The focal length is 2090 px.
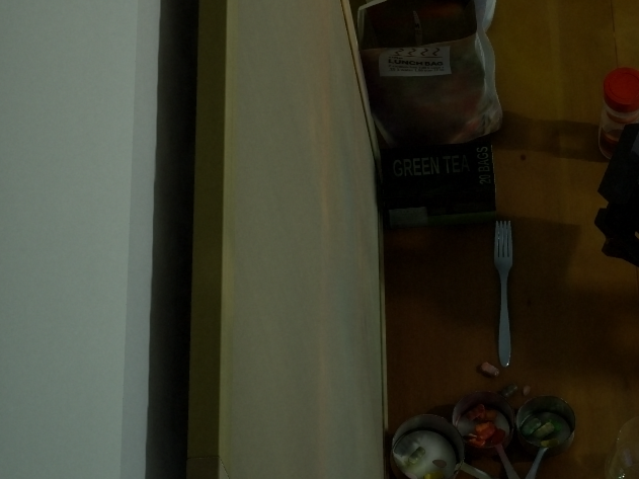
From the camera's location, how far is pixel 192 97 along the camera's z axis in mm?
1587

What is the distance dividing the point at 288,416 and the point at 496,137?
1.086 meters

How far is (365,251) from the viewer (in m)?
2.306

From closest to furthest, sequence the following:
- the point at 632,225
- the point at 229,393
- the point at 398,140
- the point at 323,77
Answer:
the point at 229,393, the point at 323,77, the point at 632,225, the point at 398,140

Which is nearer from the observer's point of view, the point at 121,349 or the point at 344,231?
the point at 121,349

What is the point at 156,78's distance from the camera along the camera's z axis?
136.8 centimetres

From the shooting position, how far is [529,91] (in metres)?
2.627

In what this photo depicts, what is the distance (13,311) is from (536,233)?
1712mm

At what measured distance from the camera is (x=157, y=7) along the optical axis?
138.9 cm

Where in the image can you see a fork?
(500, 266)

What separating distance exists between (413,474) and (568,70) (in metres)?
0.585

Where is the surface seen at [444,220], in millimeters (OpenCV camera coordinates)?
(150, -23, 2528)

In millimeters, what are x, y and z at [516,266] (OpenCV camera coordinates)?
(237, 33, 2506)

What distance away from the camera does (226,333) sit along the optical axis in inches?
50.88

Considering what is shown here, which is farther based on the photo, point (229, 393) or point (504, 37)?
point (504, 37)

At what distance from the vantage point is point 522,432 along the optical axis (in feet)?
7.867

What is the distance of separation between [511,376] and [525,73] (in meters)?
0.423

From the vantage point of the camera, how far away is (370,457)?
219.6 cm
